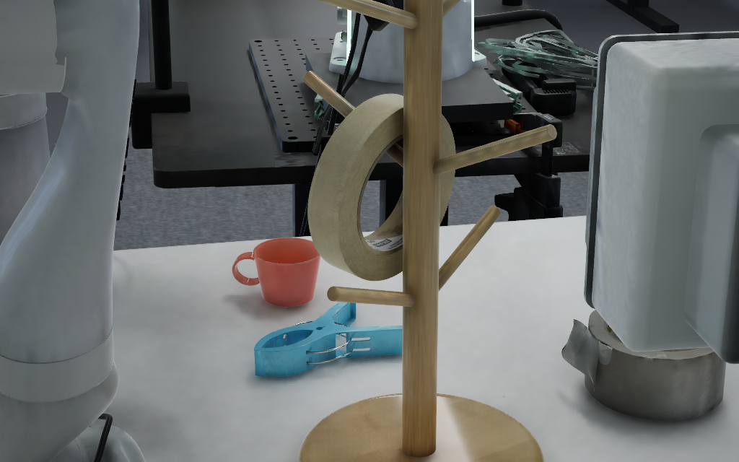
> How wide is the red plastic cup, for grasping purposes?
A) 151 millimeters
B) 73 millimeters
B)
> Measure the straight-line distance from the blue plastic clamp near 332,323 to the masking tape near 373,118.
A) 480 millimeters
B) 286 millimeters
B)
